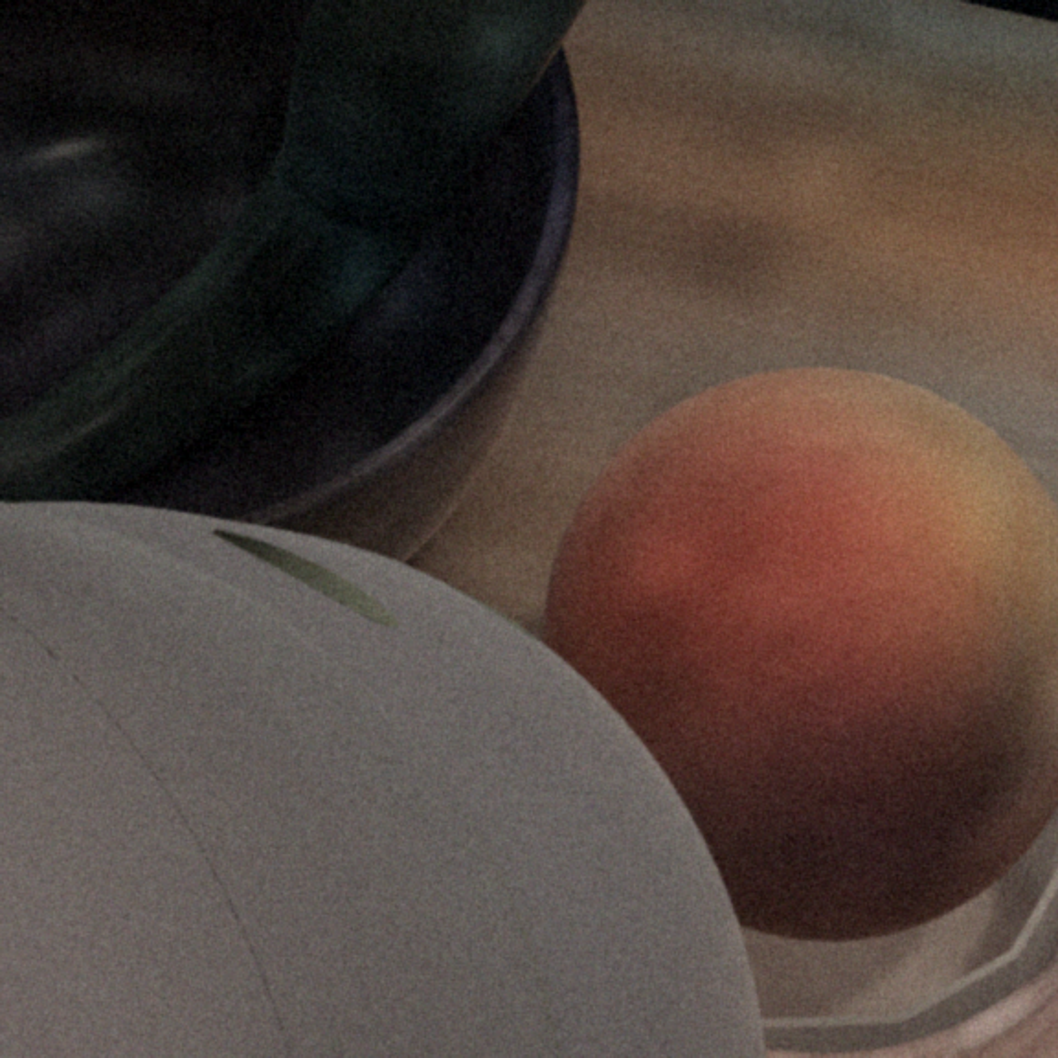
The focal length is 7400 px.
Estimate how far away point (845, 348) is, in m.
1.184
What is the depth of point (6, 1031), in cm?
46.7
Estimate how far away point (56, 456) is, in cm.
114.1
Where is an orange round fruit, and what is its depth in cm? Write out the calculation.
Location: (711, 583)
Edges: (681, 402), (1006, 871)
Size in pixels = √((1006 − 681)² + (871 − 402)²) = 571 px
True size ≈ 7.5 cm
Depth = focal length × true size / size in pixels = 7400 × 7.5 / 571 = 97.2 cm
